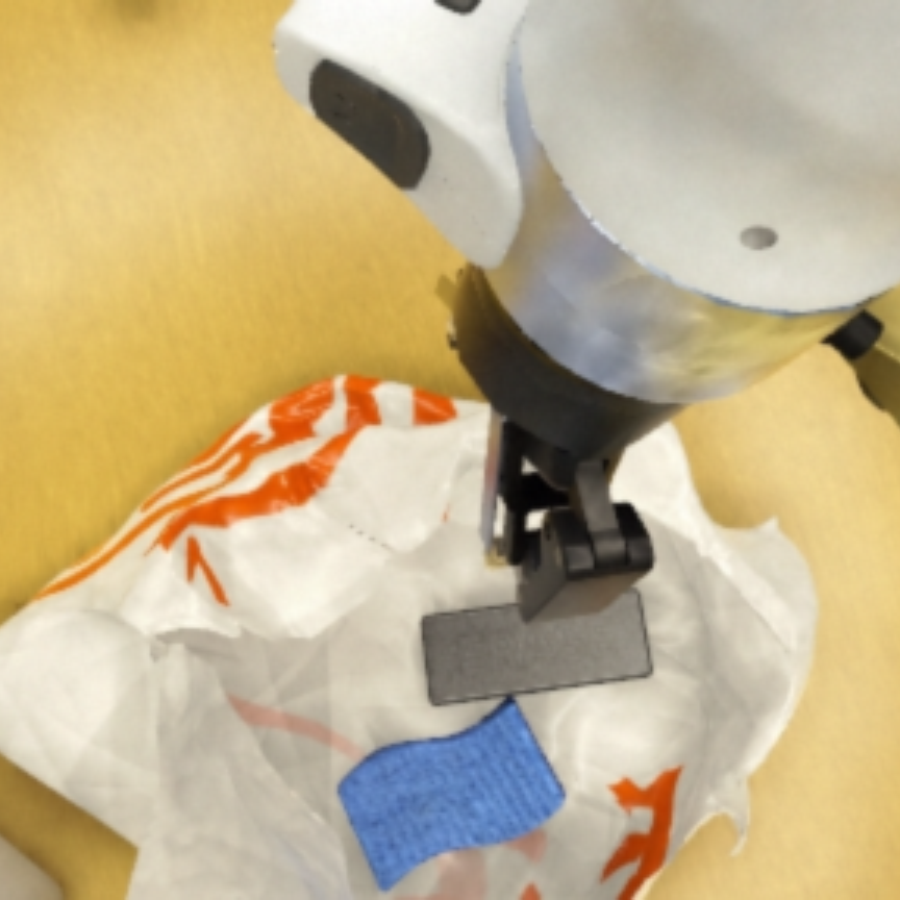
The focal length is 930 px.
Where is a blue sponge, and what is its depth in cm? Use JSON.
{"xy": [448, 776], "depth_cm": 50.9}
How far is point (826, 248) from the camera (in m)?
0.144
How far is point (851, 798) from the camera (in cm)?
53.6
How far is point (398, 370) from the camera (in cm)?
58.5
